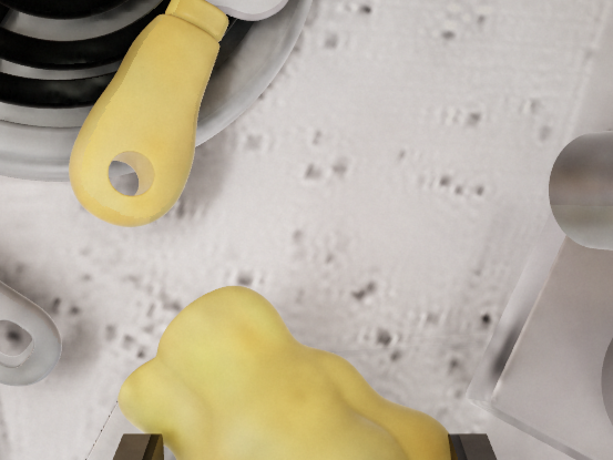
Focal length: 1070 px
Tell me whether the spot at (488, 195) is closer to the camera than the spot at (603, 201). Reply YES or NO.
NO

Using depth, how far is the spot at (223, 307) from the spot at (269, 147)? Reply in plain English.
roughly 9.1 centimetres

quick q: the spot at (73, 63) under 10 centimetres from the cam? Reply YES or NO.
NO

